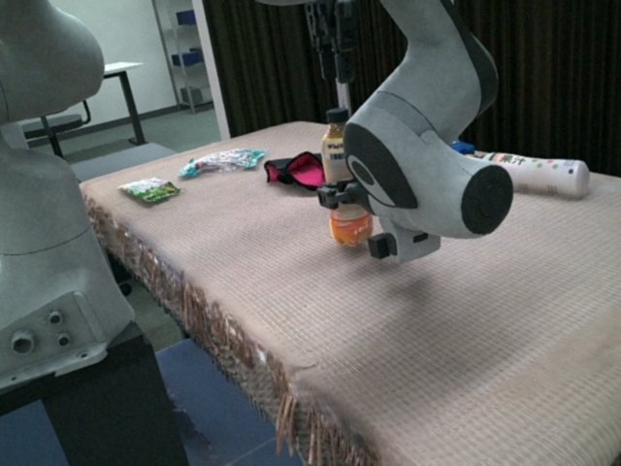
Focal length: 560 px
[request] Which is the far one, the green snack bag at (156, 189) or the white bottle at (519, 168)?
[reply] the green snack bag
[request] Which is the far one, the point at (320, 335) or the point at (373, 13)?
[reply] the point at (373, 13)
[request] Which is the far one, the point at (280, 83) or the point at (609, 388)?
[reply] the point at (280, 83)
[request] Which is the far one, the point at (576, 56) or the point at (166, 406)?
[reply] the point at (576, 56)
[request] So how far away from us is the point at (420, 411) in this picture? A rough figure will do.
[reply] 53 cm
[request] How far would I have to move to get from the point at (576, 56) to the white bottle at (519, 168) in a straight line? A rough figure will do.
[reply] 52 cm
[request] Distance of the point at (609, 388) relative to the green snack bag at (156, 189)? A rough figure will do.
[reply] 101 cm
